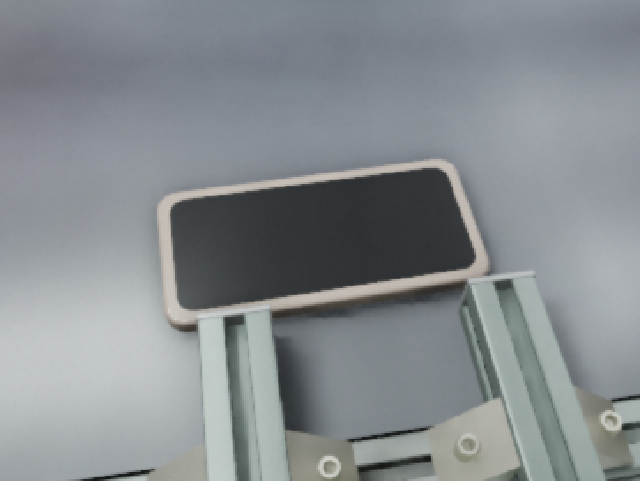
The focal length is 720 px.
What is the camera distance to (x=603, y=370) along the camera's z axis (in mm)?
312

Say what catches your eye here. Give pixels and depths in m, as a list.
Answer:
- phone (426,218): 0.347 m

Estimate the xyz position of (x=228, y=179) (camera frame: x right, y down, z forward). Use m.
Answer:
(-0.046, -0.031, 0.372)

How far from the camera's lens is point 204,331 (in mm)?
294

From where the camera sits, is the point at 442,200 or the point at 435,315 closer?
the point at 435,315

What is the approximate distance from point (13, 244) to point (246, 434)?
0.153 meters

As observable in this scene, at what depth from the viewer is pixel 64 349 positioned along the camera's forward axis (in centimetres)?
31.9

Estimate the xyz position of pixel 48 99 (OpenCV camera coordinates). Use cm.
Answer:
(-14.6, -7.6, 40.3)

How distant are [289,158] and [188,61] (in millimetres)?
93

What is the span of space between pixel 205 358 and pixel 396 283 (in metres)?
0.093

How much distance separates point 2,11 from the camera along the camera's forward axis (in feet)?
1.454

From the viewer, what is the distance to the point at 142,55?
0.423 meters

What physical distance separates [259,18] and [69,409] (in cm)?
25.5

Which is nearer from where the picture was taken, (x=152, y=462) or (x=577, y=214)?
(x=152, y=462)

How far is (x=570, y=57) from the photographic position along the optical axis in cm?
42.7

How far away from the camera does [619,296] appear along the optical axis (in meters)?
0.334

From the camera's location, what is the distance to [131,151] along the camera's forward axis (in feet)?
1.255

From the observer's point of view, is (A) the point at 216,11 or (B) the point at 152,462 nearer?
(B) the point at 152,462
